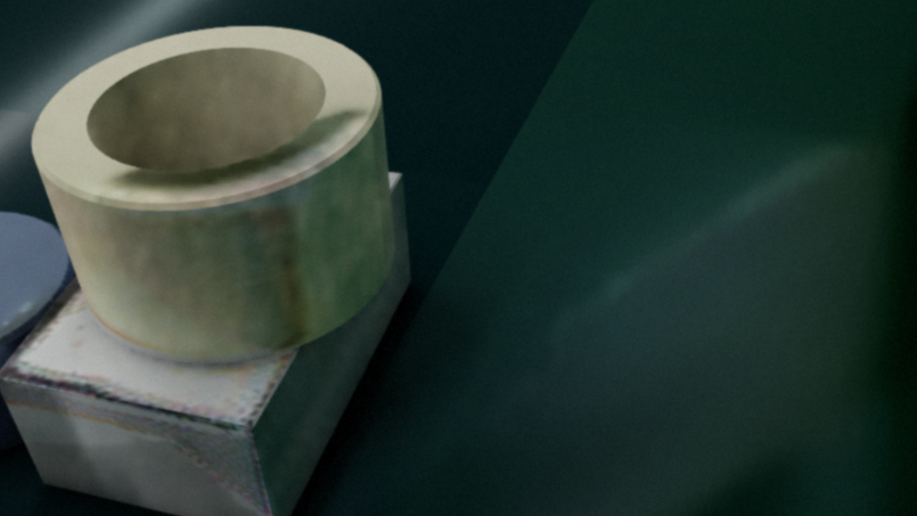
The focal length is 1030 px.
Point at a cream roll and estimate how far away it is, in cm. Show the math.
Location: (265, 189)
Edge pixels: (53, 212), (388, 178)
Apparent span = sqrt((388 - 53)^2 + (212 - 178)^2) = 337 px
Physical span: about 10.1 cm
Depth = focal length * physical span / apparent span = 1030 * 10.1 / 337 = 30.9 cm
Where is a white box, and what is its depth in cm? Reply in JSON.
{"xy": [243, 465], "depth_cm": 31.3}
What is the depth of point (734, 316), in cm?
39.7
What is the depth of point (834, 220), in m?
0.43
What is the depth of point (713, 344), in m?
0.39
